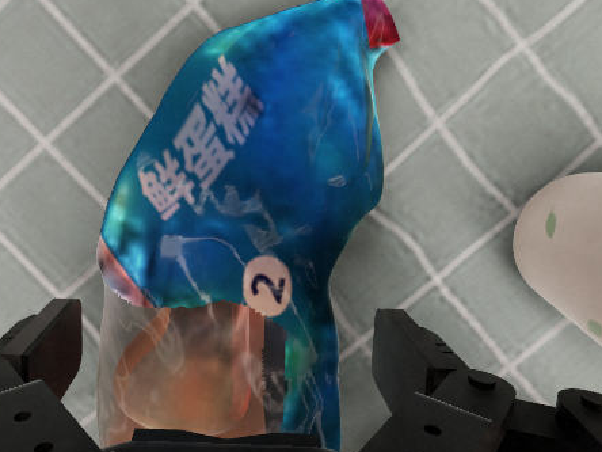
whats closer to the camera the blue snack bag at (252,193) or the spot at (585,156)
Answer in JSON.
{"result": "blue snack bag at (252,193)"}
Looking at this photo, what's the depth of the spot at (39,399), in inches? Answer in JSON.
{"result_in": 2.9}
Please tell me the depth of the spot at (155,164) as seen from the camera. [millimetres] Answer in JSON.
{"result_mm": 140}
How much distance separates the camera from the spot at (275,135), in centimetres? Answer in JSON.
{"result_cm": 14.5}
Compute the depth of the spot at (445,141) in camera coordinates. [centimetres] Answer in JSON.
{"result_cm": 19.3}
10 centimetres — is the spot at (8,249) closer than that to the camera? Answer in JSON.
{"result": false}
